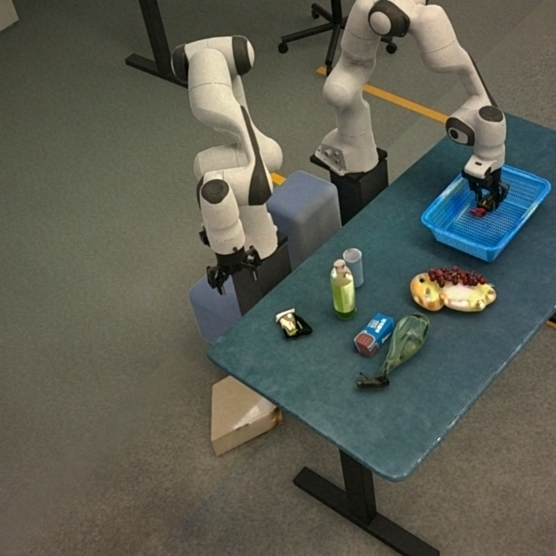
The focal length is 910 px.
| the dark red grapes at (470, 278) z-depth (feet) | 8 |
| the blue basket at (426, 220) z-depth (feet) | 9 |
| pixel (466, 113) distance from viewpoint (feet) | 9 |
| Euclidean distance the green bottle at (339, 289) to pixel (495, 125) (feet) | 2 |
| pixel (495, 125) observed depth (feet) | 8 |
